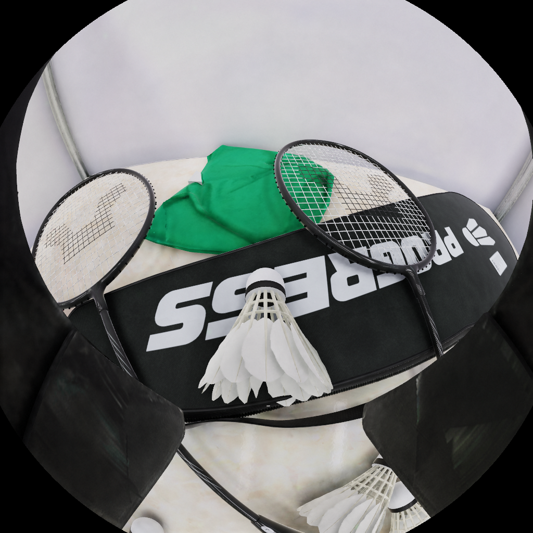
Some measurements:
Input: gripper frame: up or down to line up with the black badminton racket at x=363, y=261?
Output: up
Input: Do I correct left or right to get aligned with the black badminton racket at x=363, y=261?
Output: right
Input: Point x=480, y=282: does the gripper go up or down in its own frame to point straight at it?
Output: up
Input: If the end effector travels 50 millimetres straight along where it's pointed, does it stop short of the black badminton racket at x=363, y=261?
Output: yes
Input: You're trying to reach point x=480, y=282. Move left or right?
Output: right
